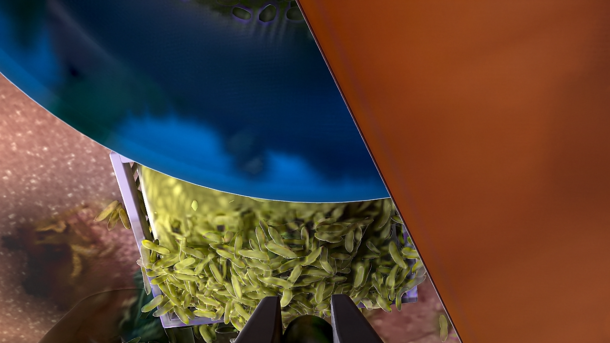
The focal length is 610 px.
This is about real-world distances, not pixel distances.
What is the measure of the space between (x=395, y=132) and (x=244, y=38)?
0.846 feet

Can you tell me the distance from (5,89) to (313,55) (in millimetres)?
731

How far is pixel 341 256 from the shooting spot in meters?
0.80

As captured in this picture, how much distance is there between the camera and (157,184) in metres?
0.81

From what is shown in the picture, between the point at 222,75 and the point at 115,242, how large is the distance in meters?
0.80

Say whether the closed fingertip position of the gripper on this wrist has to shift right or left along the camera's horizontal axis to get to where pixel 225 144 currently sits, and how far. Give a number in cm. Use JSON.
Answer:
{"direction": "left", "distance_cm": 4.4}

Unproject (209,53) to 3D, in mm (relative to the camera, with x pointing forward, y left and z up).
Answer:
(370, 57, 72)

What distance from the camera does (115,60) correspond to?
33.4 cm

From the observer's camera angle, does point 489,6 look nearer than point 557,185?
Yes

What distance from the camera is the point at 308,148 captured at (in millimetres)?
344

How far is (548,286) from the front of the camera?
16.5 centimetres

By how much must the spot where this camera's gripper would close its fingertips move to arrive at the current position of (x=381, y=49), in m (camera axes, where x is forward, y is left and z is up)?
(0.016, -0.016, 0.055)

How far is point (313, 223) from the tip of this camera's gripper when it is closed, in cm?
68.0

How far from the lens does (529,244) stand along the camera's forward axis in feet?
0.52

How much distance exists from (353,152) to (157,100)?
0.11 m

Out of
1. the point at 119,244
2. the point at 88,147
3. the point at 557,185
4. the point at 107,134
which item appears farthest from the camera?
the point at 119,244

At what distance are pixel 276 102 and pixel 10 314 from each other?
1014 mm

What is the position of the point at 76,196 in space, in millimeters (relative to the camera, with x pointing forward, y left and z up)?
(1039, 388, -43)

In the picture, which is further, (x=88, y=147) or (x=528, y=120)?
(x=88, y=147)

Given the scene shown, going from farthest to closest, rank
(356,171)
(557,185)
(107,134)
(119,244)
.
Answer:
(119,244), (356,171), (107,134), (557,185)

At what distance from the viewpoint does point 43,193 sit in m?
1.03

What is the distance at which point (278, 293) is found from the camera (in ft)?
2.67

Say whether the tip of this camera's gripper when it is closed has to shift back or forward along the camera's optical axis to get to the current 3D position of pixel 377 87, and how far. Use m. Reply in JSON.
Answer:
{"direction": "forward", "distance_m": 0.020}

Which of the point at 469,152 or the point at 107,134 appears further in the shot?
the point at 107,134

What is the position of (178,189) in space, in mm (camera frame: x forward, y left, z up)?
(797, 165, -23)

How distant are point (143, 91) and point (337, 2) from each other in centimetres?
22.8

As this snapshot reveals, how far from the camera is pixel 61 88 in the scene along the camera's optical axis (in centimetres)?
30.2
